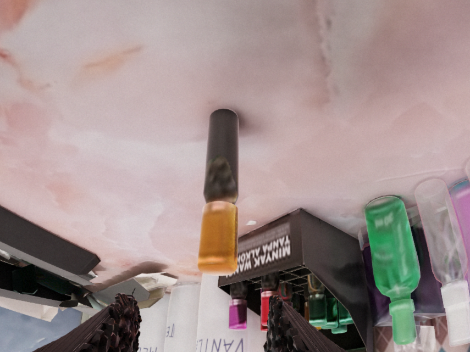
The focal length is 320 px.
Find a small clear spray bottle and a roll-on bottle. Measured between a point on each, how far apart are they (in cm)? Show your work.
Small clear spray bottle: at (435, 194), depth: about 18.8 cm
Roll-on bottle: at (211, 233), depth: about 12.8 cm
Difference in the image plane: about 16.7 cm
Depth difference = 18.8 - 12.8 = 6.0 cm
Total distance = sqrt(difference in the image plane^2 + depth difference^2) = sqrt(16.7^2 + 6.0^2) = 17.7 cm
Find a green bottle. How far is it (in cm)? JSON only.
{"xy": [391, 222], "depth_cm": 21.0}
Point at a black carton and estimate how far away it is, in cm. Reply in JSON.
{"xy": [15, 241], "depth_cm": 30.7}
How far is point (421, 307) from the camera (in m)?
0.198
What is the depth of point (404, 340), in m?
0.178
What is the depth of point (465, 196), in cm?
18.5
